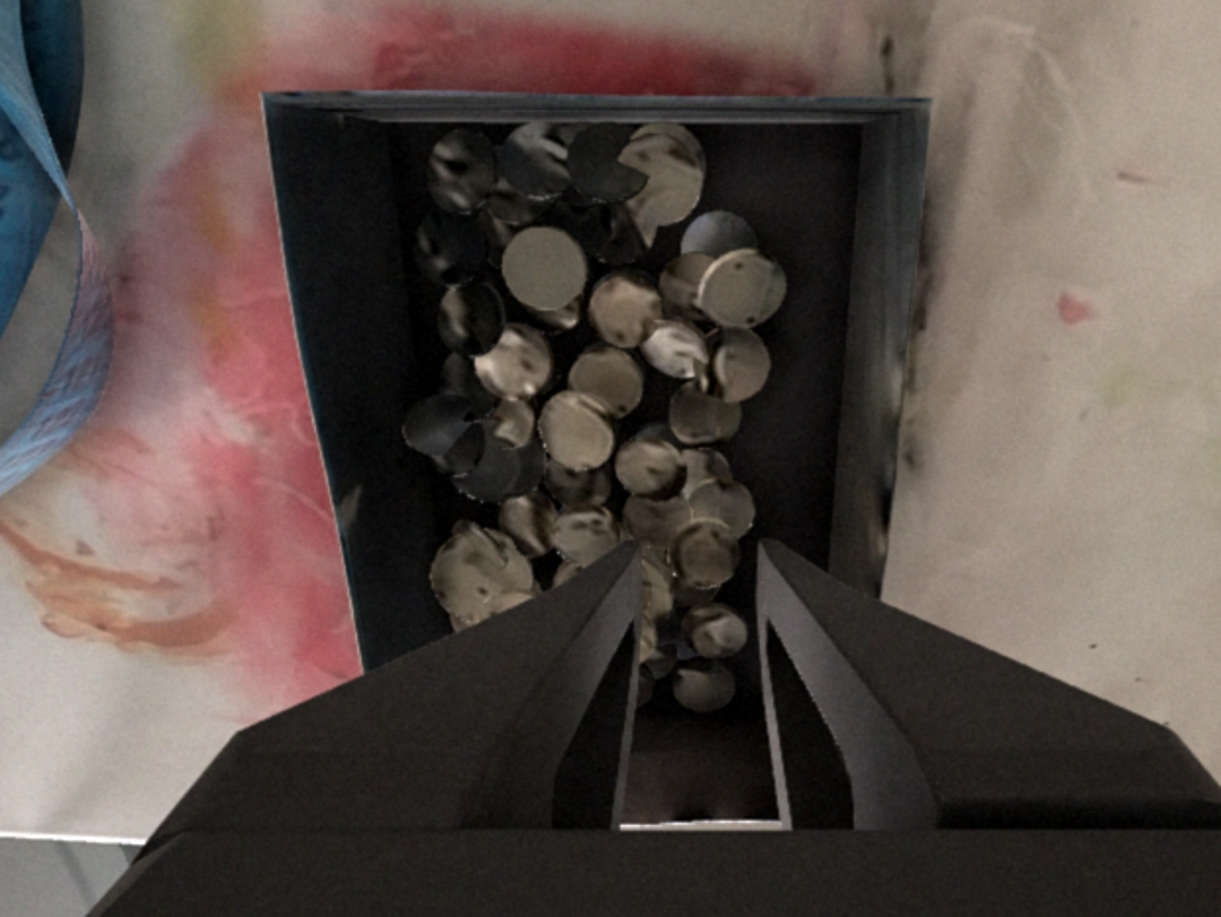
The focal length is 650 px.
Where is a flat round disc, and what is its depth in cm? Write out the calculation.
Position in the image: (562, 273)
Endpoints: (544, 225), (544, 310)
Size in the image = 310 - 225 = 85 px
Real size ≈ 1.4 cm
Distance from the camera = focal length * real size / size in the image = 650 * 1.4 / 85 = 10.7 cm
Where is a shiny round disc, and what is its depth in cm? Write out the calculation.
Position in the image: (711, 542)
Endpoints: (667, 551), (739, 551)
Size in the image = 739 - 667 = 72 px
Real size ≈ 1.4 cm
Distance from the camera = focal length * real size / size in the image = 650 * 1.4 / 72 = 12.6 cm
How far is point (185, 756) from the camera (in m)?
0.151
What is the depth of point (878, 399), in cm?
9.6
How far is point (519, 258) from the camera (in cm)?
10.4
